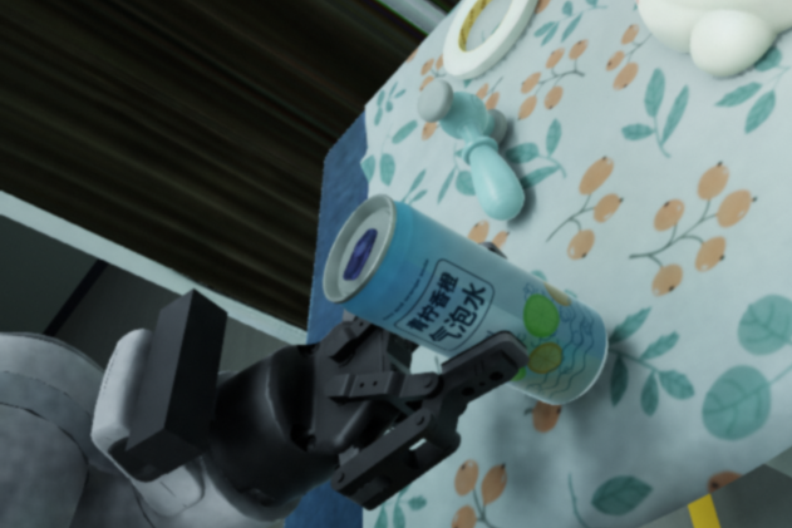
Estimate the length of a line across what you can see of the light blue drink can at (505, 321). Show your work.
Physical size ≈ 14.9 cm
Endpoints: (336, 237), (601, 369)
Apparent size = √((601 − 336)² + (369 − 237)²) = 296 px
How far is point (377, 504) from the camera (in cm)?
39.1
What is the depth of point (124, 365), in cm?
41.3
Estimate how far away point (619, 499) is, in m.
0.399
